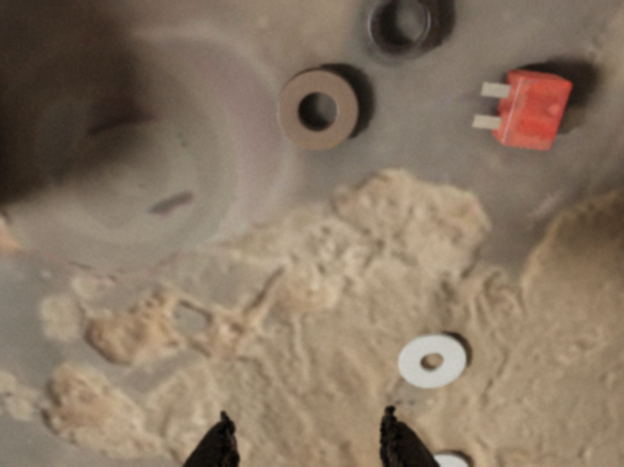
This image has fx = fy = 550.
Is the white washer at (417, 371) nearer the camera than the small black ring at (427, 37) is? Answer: no
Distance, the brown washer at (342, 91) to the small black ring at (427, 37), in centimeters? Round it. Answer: 3 cm
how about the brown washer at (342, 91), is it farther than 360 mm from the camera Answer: no
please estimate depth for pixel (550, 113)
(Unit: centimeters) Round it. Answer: 16 cm
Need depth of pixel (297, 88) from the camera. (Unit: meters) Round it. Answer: 0.16 m
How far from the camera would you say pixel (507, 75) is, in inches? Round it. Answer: 6 in
